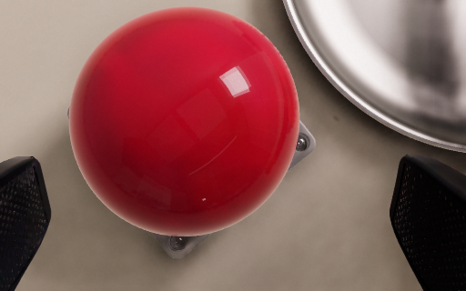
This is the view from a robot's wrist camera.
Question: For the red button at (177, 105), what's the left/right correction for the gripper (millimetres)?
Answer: Left: 14 millimetres

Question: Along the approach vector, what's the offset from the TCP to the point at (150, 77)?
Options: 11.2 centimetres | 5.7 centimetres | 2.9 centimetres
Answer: 2.9 centimetres

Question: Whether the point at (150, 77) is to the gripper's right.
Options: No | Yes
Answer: No

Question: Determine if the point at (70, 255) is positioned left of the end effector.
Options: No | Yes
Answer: Yes

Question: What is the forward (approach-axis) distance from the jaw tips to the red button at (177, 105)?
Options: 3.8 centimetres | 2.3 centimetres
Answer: 2.3 centimetres

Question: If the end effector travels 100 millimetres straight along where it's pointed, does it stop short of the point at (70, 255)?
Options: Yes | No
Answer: No

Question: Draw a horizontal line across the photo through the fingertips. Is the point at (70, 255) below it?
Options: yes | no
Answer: yes

